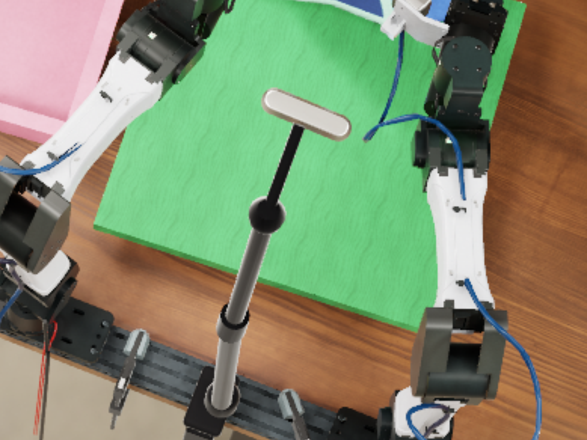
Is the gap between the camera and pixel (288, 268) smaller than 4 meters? Yes.
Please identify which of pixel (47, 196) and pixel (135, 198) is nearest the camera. Pixel (47, 196) is nearer the lens.
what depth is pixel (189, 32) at 2.96 meters or so.
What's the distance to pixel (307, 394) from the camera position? About 3.33 meters from the camera.
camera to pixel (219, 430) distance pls Around 3.27 meters.
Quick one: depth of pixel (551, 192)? 3.46 meters.
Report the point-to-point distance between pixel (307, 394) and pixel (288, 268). Roughly 0.16 meters.
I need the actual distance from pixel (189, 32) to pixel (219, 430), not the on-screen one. Approximately 0.57 meters.
